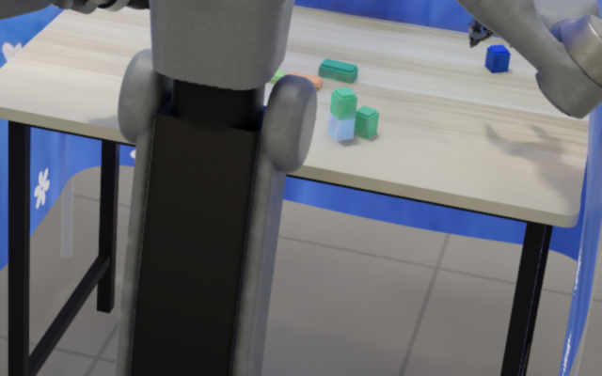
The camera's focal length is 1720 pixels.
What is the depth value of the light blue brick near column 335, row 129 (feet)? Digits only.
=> 9.2
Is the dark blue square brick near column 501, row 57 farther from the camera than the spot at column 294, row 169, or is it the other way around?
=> dark blue square brick near column 501, row 57
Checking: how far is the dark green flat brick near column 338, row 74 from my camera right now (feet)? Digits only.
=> 9.8
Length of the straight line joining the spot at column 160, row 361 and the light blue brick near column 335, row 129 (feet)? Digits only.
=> 1.6
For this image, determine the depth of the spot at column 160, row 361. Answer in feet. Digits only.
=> 8.5
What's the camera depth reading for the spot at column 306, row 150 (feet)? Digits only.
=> 8.3
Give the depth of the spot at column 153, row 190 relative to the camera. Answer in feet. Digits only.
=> 8.2
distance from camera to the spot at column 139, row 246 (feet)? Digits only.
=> 8.4
